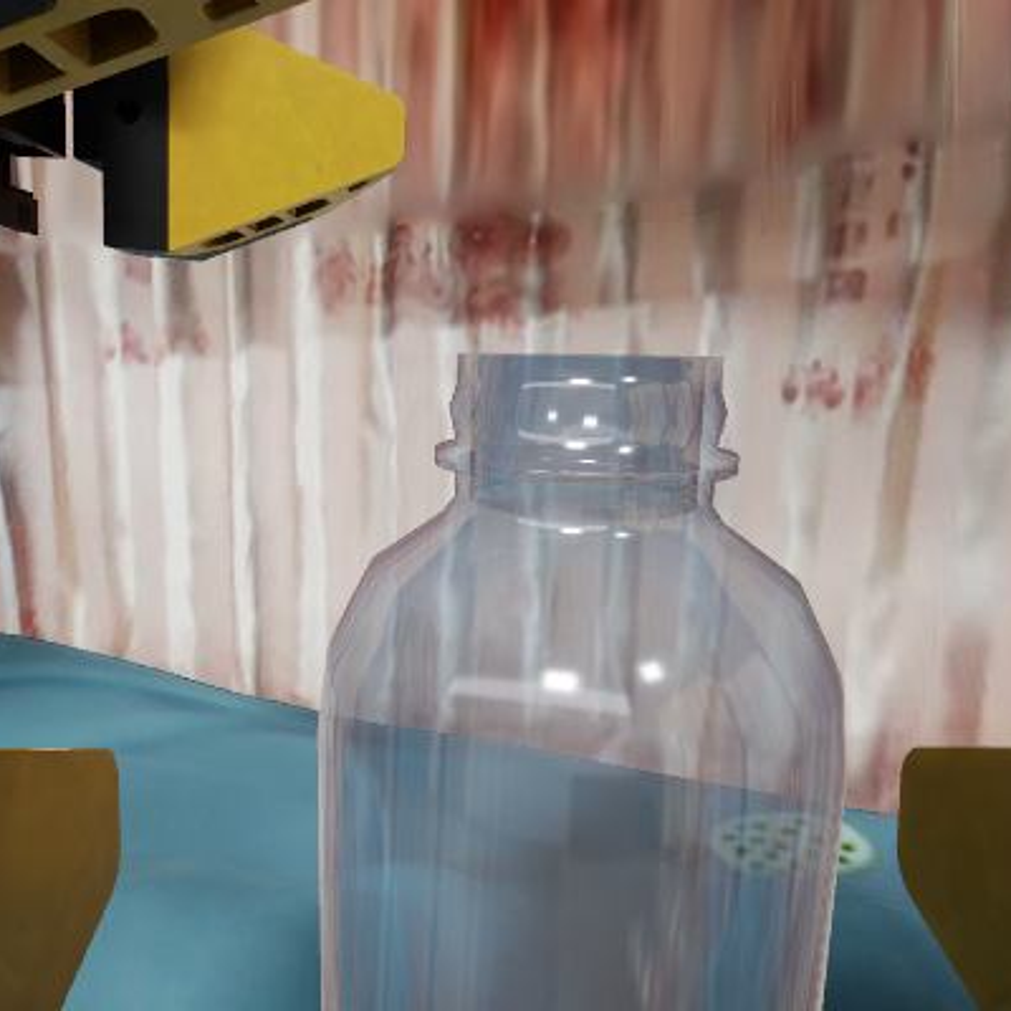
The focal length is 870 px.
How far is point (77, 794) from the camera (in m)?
0.082
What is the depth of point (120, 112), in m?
0.210
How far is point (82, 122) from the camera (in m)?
0.208
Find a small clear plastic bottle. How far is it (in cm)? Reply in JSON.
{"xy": [572, 640], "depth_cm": 6.7}
